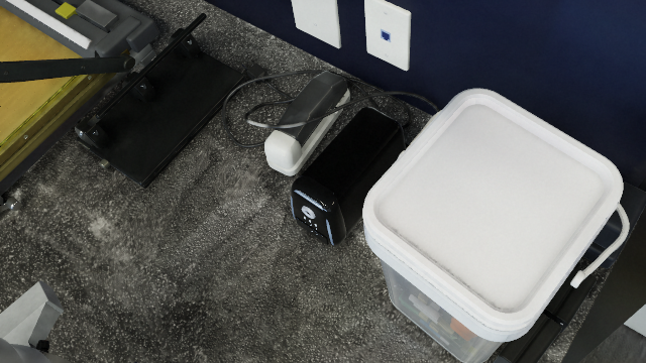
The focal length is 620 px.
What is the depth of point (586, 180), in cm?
58.7
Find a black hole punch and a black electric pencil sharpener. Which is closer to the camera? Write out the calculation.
Black hole punch: at (134, 134), depth ≈ 94.0 cm
Black electric pencil sharpener: at (346, 187), depth ≈ 76.8 cm
Depths: 76.8 < 94.0
Closer to the camera: black electric pencil sharpener
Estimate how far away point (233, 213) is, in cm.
87.9
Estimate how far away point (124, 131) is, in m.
0.94
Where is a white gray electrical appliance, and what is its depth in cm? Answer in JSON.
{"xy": [282, 144], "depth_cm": 85.0}
